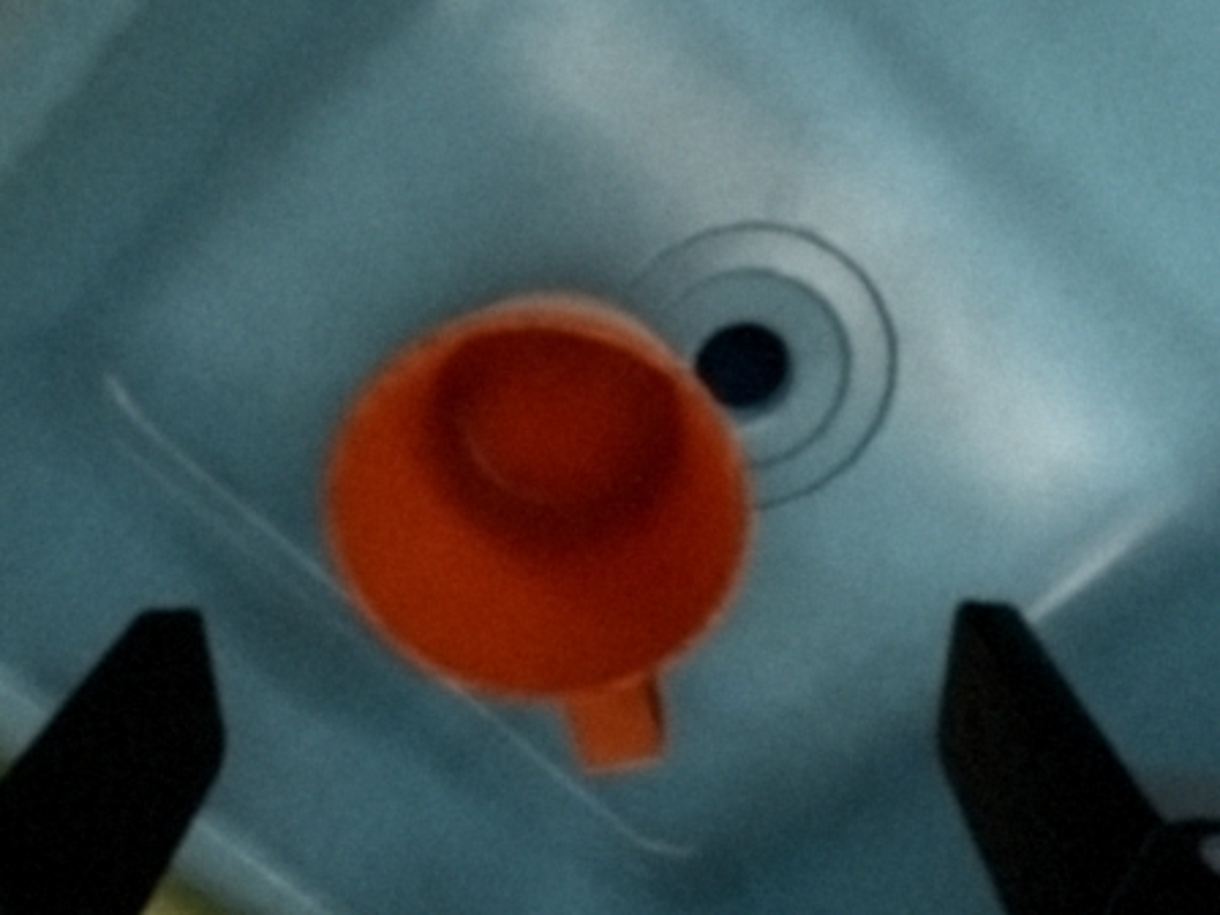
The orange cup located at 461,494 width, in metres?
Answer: Something like 0.055 m.
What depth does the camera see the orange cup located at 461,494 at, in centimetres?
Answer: About 17.7 cm.
